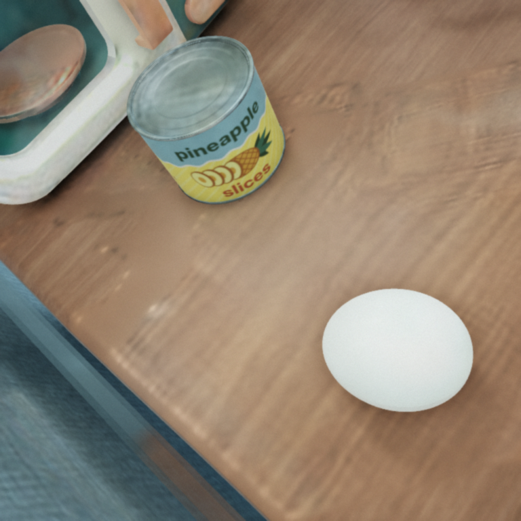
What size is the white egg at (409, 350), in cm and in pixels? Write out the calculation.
Actual span ≈ 4.9 cm
Edge pixels: (322, 350), (472, 350)
Span in the image = 472 - 322 = 150 px
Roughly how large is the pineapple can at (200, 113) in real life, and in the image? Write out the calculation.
Actual span ≈ 8.2 cm
Edge pixels: (173, 47), (237, 200)
Span in the image = √((237 - 173)² + (200 - 47)²) = 166 px
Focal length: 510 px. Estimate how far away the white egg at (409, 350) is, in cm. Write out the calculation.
Depth = focal length × actual span / span in the image = 510 × 4.9 / 150 = 16.7 cm
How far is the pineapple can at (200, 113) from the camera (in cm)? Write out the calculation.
Depth = focal length × actual span / span in the image = 510 × 8.2 / 166 = 25.2 cm
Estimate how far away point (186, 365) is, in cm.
23.0
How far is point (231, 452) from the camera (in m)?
0.205
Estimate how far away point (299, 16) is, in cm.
32.2
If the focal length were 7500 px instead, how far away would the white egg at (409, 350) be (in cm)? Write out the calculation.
Depth = focal length × actual span / span in the image = 7500 × 4.9 / 150 = 245.0 cm
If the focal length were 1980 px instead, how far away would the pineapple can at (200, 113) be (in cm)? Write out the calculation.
Depth = focal length × actual span / span in the image = 1980 × 8.2 / 166 = 97.8 cm
